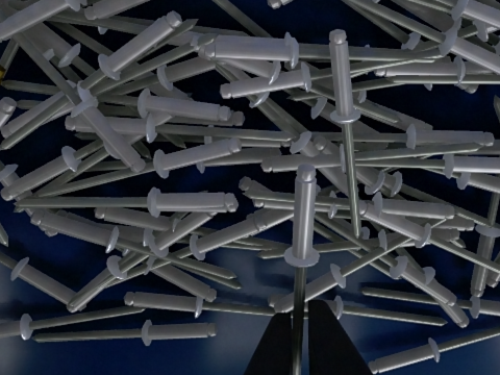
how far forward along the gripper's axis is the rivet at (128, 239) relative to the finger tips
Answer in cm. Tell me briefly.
2.8 cm more.

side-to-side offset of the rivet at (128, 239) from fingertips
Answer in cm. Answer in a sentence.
That's 3.7 cm left.

